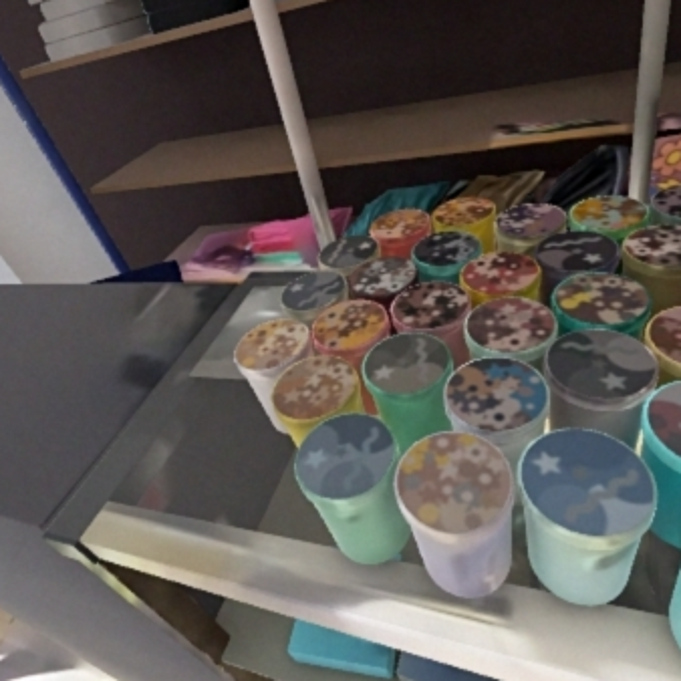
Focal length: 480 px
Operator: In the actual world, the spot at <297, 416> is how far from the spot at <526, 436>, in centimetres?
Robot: 11.3 centimeters
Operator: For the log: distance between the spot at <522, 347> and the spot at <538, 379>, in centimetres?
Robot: 2.4 centimeters
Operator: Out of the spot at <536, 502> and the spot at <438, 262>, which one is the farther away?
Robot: the spot at <438, 262>
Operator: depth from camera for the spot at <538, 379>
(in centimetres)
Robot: 23.0 centimeters
